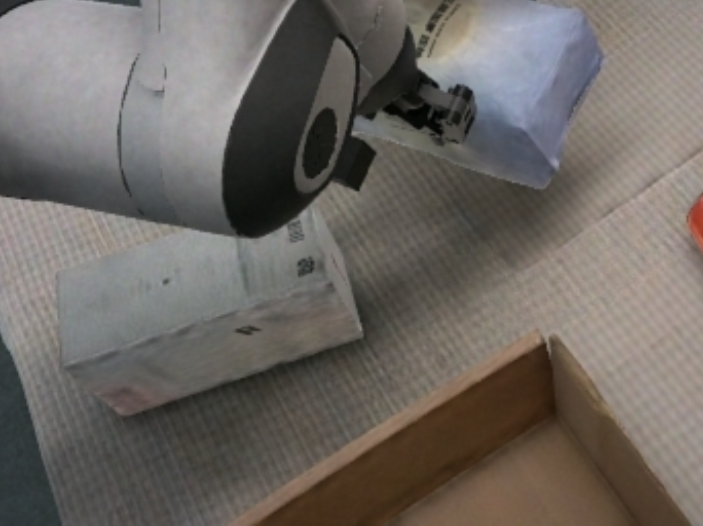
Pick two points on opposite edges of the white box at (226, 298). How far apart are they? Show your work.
True size ≈ 21.3 cm
Edge pixels: (59, 354), (343, 260)
Size in pixels = √((343 − 59)² + (354 − 260)²) = 299 px
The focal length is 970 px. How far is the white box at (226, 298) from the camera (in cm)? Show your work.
Distance = focal length × true size / size in pixels = 970 × 21.3 / 299 = 69.1 cm
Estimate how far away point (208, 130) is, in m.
0.386
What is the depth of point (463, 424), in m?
0.652
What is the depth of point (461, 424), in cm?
65.1
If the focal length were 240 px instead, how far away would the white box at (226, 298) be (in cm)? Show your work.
Distance = focal length × true size / size in pixels = 240 × 21.3 / 299 = 17.1 cm
